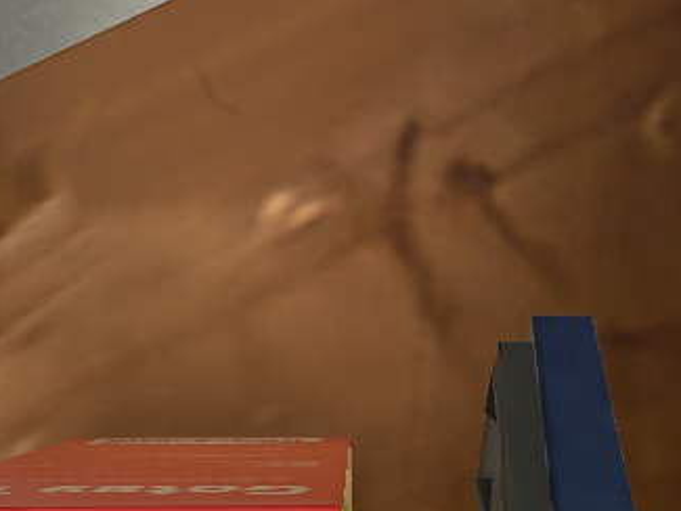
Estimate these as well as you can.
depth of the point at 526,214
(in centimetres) Close to 18.7 centimeters.
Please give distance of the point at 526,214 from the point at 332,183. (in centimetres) ~2.4 centimeters
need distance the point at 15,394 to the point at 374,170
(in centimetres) About 5.1 centimeters.
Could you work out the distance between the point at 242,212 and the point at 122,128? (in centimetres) Roughly 1.8 centimeters.
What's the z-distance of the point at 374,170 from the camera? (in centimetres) Around 18.8 centimeters.
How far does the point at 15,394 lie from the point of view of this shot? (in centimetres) The camera is 18.7 centimeters from the point at 15,394.
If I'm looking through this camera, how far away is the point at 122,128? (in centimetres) Around 18.9 centimeters.
